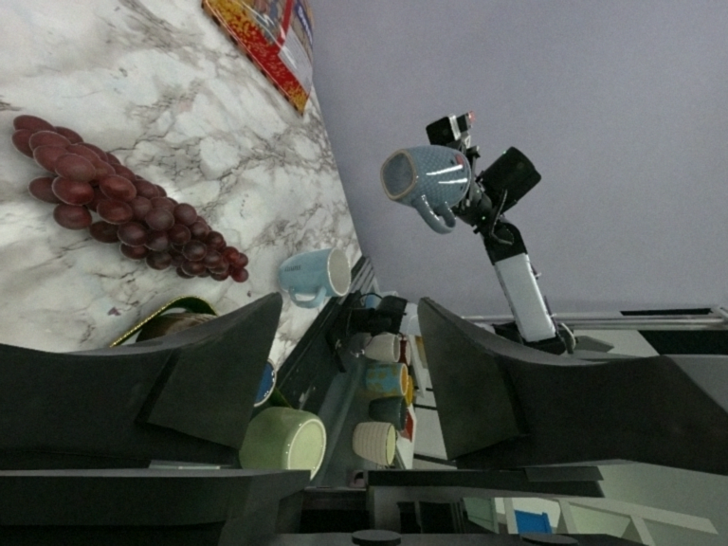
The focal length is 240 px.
Query: How much do the fingers need to go left or right to get in line with the grey blue mug at (434, 178)?
Result: 7.4 cm right
Query: How far am I from the dark red grapes at (134, 198), measured at the fingertips?
Result: 22.6 cm
Query: Approach-axis distance from fingertips to the grey blue mug at (434, 178), please.
Result: 13.6 cm
Query: How much more must the gripper move forward for its fingers to be level with the light blue mug at (318, 265)?
Result: 16.5 cm
Query: What depth does the camera see pixel (525, 184) at?
Result: 37.4 cm
Query: In this image, how far are the gripper's fingertips from pixel (102, 304)?
Result: 24.4 cm
